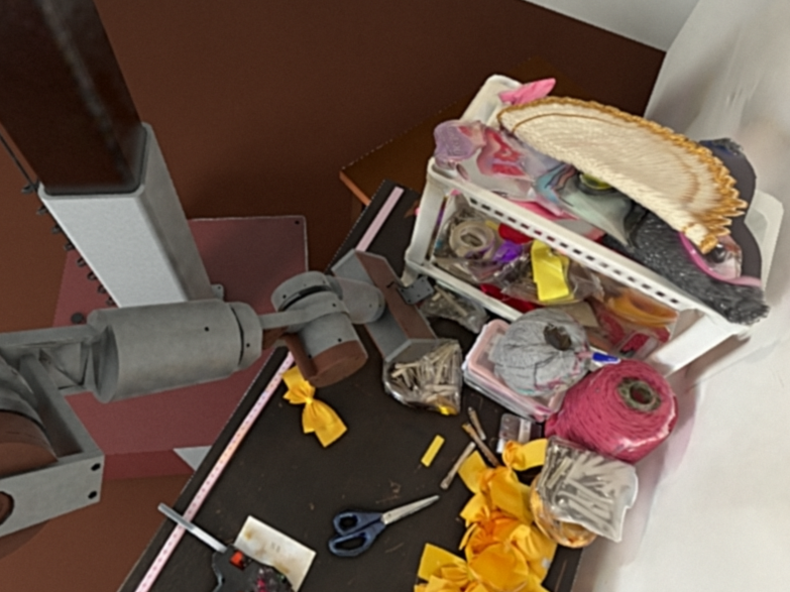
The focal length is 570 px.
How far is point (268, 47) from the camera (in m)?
2.248
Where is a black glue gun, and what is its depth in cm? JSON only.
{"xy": [234, 572], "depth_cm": 67.1}
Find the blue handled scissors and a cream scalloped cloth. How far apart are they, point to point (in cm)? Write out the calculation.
Blue handled scissors: at (366, 531), depth ≈ 71.6 cm
Cream scalloped cloth: at (666, 173), depth ≈ 61.8 cm
Gap across the image ≈ 54.2 cm
Depth gap = 71.6 − 61.8 = 9.8 cm
Total distance = √(gap across the image² + depth gap²) = √(54.2² + 9.8²) = 55.1 cm
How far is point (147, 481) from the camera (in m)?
1.429
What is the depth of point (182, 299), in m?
1.073
